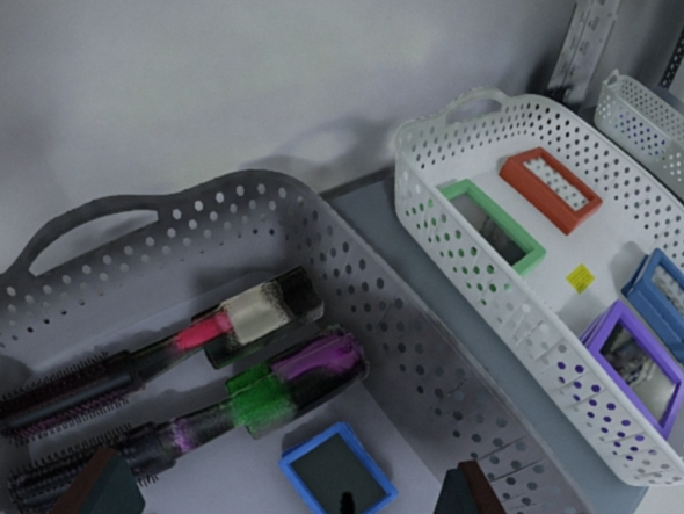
The estimated distance from the hair brush at pixel x=99, y=389 to the red mirror at pixel x=536, y=203 is 39 cm.
The image puts the blue framed mirror at pixel x=678, y=296 at a depth of 24 cm.
Looking through the camera, the white basket at pixel x=610, y=239 is about 32 cm away.
The vector from the spot at x=106, y=411 to the blue framed mirror at pixel x=678, y=296 has a length of 46 cm.
